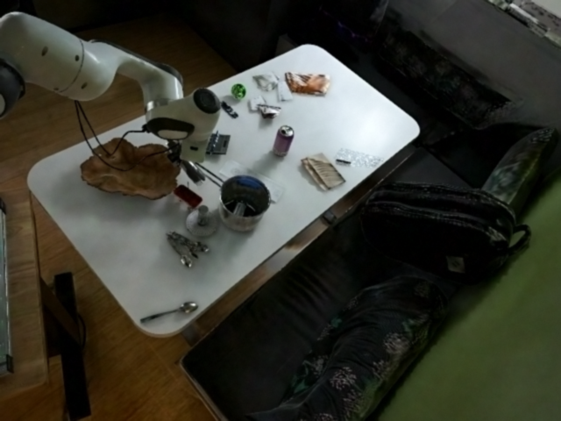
> Between the floral bolster cushion seen at (x=345, y=363) and the striped beige folded sheet seen at (x=332, y=180), which is nearer the lens?
floral bolster cushion
> farther from camera: the measuring spoons seen at (x=185, y=259) or point (x=473, y=160)?
point (x=473, y=160)
> I need the actual distance from the black backpack seen at (x=441, y=225) to the silver pot seen at (x=233, y=190), not the on-screen one. (Unit: m) Digits only.
0.8
> What distance separates the silver pot seen at (x=233, y=190) from the camera? (Unit: m) Digits only.
1.3
> Range to the black backpack seen at (x=441, y=225)? (Unit: m) Digits only.
1.3
> How much distance separates the camera from the orange striped packet seen at (x=318, y=83)? (Unit: m) Digits only.
1.8
> In this picture, how far from the camera is point (x=121, y=210)? (Unit: m) Digits only.
1.2
> Is point (x=64, y=107) more in the foreground than point (x=41, y=394)?
no
